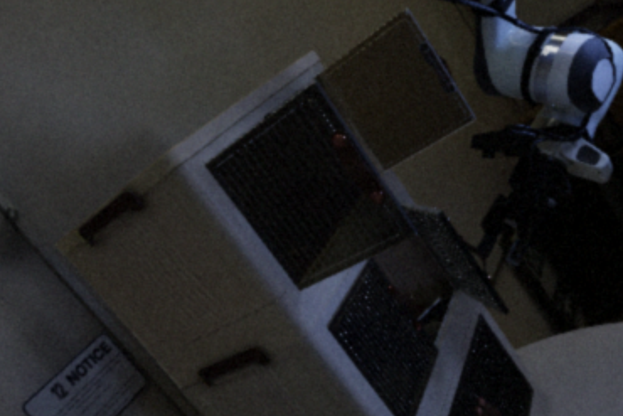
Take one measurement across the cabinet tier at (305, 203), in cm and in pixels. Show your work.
Physical size: about 63.8 cm
Endpoints: (125, 324), (464, 98)
Size in the image = sqrt((464 - 125)^2 + (324 - 98)^2) = 407 px
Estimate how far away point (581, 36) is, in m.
0.820
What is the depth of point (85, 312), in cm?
114.3
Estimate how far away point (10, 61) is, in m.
1.202
